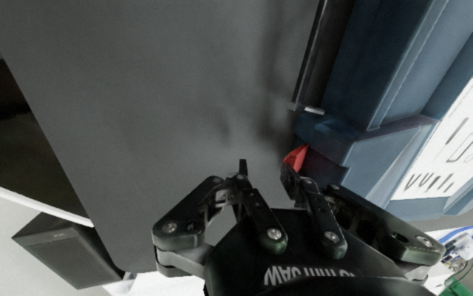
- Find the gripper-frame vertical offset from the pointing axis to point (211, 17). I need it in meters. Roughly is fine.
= up: 0.15
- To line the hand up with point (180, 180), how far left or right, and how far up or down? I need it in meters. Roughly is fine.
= left: 0.11 / down: 0.04
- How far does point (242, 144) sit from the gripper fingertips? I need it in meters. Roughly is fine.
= 0.05
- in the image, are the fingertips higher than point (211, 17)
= no
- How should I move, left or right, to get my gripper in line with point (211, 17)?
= left
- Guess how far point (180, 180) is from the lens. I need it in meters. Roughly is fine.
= 0.22
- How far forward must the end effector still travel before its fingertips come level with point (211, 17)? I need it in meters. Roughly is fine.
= 0.02
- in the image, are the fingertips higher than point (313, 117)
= no
